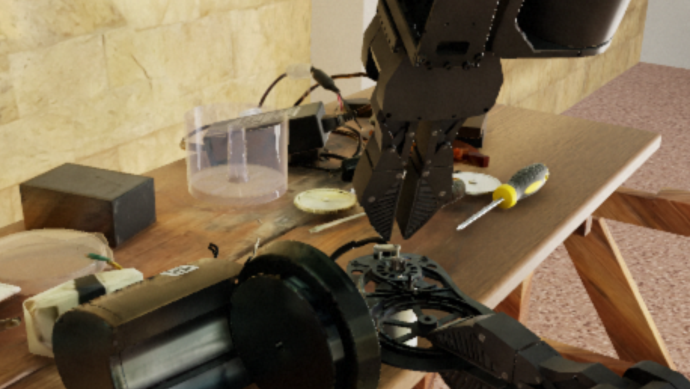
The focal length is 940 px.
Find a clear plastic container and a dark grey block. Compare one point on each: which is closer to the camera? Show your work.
Clear plastic container: pixel (246, 162), depth: about 99.5 cm
Dark grey block: pixel (100, 196), depth: about 89.2 cm
Depths: 89.2 < 99.5
Closer to the camera: dark grey block
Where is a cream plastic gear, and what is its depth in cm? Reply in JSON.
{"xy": [326, 201], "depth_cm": 100.8}
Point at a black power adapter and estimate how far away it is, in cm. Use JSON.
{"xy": [300, 124], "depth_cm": 109.1}
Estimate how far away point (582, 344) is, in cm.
231.4
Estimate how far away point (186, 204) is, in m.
1.016
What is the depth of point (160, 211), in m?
0.994
